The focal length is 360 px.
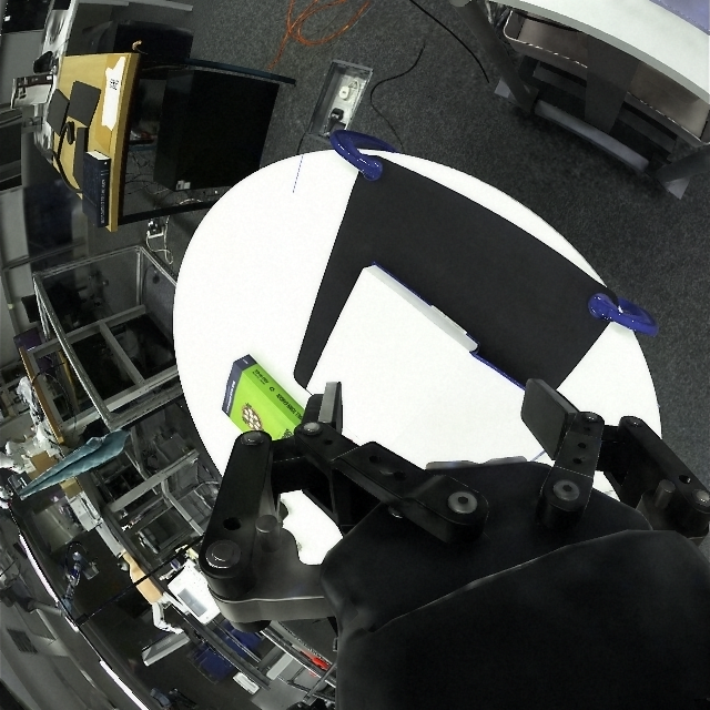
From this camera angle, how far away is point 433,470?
0.092 m

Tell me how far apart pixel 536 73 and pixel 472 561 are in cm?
111.2

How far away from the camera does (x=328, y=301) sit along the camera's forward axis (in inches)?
21.91

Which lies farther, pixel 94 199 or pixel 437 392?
pixel 94 199

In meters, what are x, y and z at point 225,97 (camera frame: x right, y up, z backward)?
(-0.500, 0.997, -1.063)

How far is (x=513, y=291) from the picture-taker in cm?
39.2

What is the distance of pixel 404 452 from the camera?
54.4cm

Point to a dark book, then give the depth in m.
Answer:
(92, 182), 0.856 m

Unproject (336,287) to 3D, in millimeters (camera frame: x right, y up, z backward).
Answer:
(-28, 103, -538)

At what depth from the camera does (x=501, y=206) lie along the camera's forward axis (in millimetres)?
362

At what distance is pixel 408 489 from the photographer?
0.075m

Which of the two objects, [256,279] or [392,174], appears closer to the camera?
[392,174]

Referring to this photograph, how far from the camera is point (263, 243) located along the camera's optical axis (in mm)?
592

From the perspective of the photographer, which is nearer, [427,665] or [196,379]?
[427,665]

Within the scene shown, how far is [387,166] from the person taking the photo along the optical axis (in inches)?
16.37

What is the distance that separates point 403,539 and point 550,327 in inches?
15.36

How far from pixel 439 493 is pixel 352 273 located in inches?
18.36

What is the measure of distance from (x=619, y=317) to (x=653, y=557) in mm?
377
